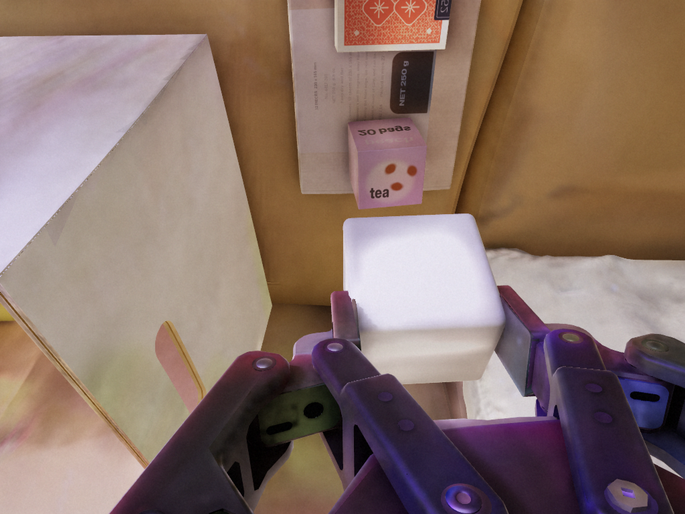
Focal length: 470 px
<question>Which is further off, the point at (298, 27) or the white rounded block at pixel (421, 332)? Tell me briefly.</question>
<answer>The farther one is the point at (298, 27).</answer>
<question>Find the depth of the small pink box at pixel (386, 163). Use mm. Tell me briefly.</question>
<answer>The depth is 412 mm.</answer>
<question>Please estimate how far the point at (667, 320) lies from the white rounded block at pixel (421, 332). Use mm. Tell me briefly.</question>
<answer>Straight line: 436 mm.</answer>
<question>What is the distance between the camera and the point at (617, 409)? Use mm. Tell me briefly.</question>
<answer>It's about 90 mm away.</answer>
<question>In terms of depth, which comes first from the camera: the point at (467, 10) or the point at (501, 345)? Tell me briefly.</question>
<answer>the point at (501, 345)</answer>
